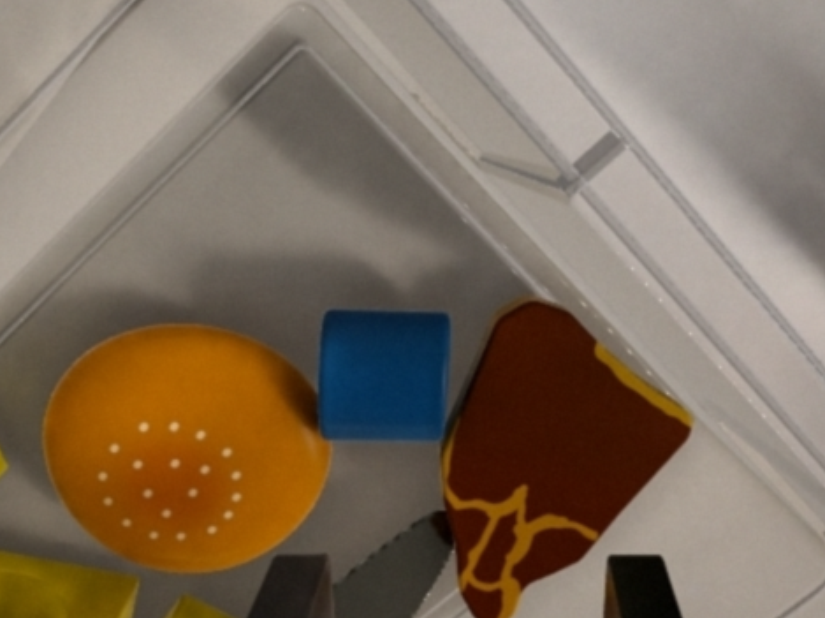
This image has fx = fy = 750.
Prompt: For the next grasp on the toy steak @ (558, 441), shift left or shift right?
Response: Right.

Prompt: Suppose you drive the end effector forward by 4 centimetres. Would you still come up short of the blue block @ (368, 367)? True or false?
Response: True.

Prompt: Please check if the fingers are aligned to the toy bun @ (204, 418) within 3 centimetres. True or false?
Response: False.

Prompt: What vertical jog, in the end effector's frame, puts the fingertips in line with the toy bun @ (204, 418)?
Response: Down 1.3 centimetres.

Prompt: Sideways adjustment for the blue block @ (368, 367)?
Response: Left 2.6 centimetres.

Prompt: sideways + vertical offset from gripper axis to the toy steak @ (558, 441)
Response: Right 2.0 centimetres; down 2.5 centimetres.

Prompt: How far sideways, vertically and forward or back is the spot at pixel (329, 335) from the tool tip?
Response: Left 3.5 centimetres; up 0.8 centimetres; forward 8.0 centimetres.

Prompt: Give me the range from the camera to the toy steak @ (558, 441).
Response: About 19.5 centimetres.

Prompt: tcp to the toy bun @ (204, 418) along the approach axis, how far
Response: About 8.0 centimetres.

